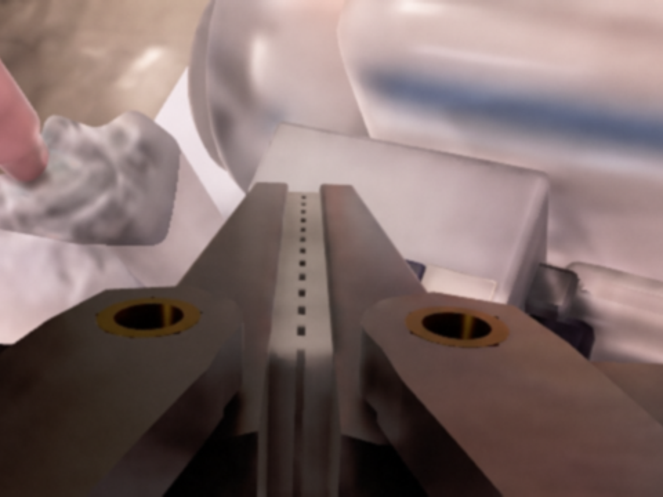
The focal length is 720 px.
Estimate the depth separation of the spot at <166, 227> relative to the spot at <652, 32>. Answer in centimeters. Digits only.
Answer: 23.7
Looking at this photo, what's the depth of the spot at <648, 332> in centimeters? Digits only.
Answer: 14.7
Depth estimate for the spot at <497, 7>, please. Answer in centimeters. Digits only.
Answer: 11.7
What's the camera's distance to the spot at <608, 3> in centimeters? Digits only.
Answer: 11.2
